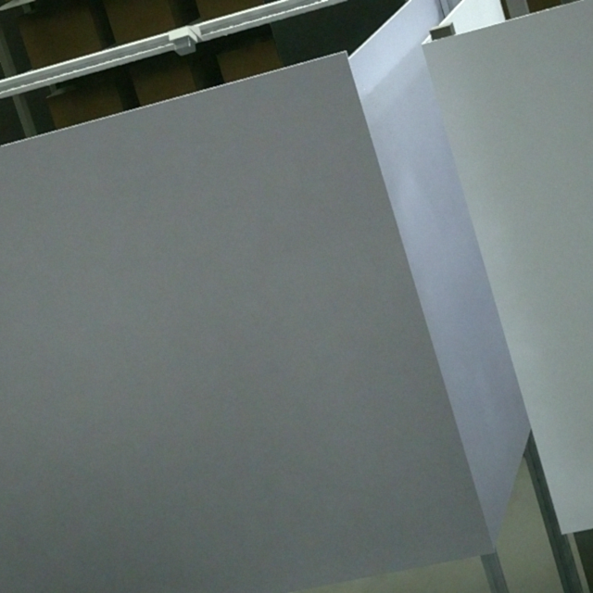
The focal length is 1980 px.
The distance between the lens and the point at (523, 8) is 4.61 meters.
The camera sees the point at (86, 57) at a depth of 4.88 meters.
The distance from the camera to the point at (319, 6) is 4.72 meters.
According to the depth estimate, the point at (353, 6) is 4.90 meters from the camera.
